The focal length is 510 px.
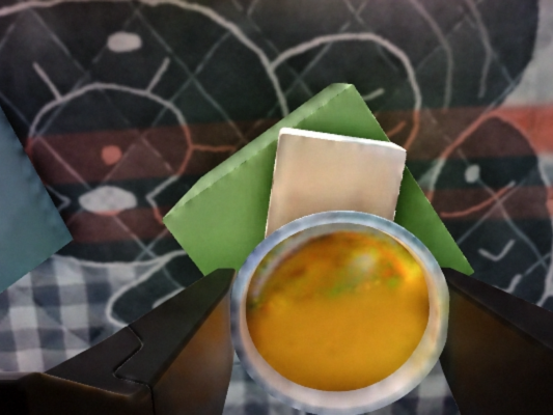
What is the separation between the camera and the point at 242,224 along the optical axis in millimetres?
134

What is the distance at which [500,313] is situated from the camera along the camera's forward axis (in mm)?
79

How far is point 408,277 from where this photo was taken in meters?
0.098

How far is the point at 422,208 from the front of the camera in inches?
5.19

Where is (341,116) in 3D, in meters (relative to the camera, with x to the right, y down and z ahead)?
(0.016, -0.023, 0.127)

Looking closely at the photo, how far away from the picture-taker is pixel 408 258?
0.317 ft

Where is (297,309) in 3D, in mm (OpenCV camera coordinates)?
(4, 20, 100)

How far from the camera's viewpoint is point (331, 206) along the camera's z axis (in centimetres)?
11.9

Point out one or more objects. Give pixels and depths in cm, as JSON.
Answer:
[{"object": "small bowl", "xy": [295, 332], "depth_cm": 10.1}]

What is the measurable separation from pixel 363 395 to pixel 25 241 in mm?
124

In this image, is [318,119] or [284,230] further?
[318,119]

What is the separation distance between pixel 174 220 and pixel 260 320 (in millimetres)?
45

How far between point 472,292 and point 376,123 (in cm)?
5.3

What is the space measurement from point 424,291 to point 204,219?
0.061 m

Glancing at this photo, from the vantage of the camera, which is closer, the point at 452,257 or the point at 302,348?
the point at 302,348

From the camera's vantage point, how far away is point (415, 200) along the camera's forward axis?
0.131 metres

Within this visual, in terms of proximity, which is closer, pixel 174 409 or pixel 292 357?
pixel 174 409

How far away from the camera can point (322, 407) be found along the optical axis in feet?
0.327
